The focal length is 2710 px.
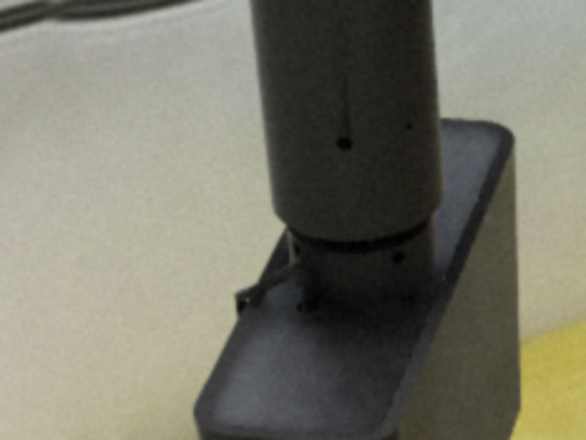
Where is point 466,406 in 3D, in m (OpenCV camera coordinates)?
(0.044, 0.047, 0.681)

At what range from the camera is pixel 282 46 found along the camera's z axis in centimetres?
61.4

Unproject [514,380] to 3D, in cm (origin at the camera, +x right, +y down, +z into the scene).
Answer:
(6.0, 4.4, 74.0)

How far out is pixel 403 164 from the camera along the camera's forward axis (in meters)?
0.63

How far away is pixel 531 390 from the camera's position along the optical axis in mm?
967

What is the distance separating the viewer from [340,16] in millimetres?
605

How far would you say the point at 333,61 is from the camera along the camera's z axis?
61.1cm

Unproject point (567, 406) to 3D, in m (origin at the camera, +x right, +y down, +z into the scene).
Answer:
(0.097, 0.066, 0.958)

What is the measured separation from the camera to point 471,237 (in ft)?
2.20

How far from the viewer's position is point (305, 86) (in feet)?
2.02

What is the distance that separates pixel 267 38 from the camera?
0.62 m

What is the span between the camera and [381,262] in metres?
0.64
